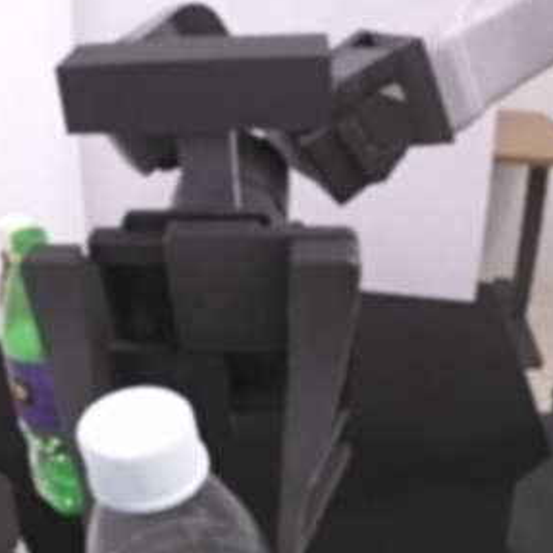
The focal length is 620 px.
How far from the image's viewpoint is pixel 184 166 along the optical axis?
225 mm

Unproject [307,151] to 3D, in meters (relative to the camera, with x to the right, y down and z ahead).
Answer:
(0.013, -0.053, 0.259)

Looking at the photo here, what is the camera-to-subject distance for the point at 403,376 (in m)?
0.659

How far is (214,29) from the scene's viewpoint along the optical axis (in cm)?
24.6

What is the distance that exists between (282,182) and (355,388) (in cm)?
39.8

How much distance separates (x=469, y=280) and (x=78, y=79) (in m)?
0.695

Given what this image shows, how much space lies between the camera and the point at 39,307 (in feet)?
0.624

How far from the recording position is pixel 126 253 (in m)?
0.202

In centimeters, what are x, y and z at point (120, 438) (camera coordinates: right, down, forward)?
(-3.7, 4.0, 14.6)

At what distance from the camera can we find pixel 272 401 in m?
0.247

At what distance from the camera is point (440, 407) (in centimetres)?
60.8

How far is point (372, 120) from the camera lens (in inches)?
10.37

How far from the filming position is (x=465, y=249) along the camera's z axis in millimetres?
784

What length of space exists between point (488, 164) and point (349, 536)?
0.479m

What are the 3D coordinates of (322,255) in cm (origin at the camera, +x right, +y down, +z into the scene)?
(1.3, -0.6, 18.1)
